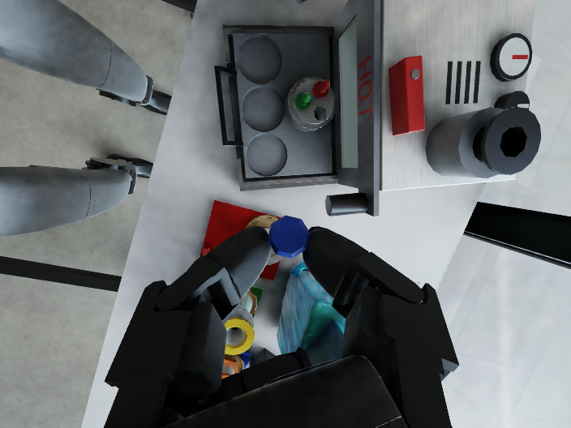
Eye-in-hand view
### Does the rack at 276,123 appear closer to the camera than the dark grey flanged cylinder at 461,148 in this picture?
no

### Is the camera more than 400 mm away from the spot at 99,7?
yes

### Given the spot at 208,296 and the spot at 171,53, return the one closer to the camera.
spot at 208,296

